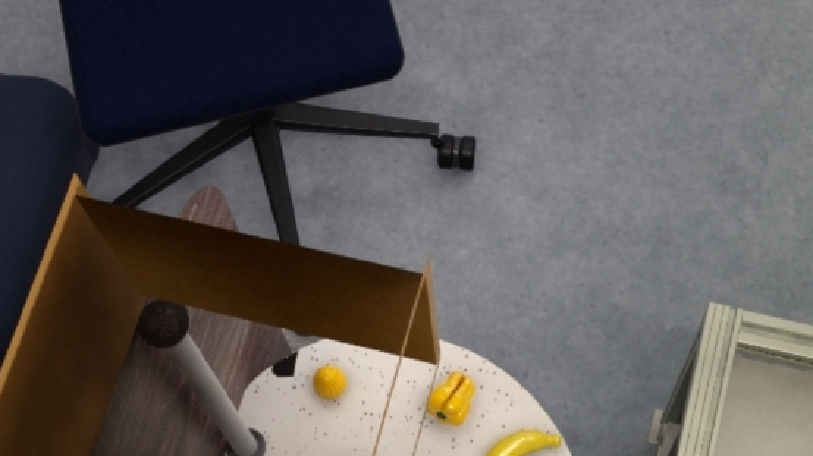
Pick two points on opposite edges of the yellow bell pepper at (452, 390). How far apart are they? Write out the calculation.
Actual size ≈ 6.1 cm
Opposite edges: (443, 424), (458, 372)
Size in pixels = √((458 − 443)² + (424 − 372)²) = 54 px
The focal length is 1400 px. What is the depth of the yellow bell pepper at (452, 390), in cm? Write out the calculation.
Distance = focal length × actual size ÷ size in pixels = 1400 × 6.1 ÷ 54 = 158.1 cm
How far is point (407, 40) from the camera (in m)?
2.409
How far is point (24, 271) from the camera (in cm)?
207.7
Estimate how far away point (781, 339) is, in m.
1.605
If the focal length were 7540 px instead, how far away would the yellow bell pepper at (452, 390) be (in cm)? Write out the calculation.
Distance = focal length × actual size ÷ size in pixels = 7540 × 6.1 ÷ 54 = 851.7 cm
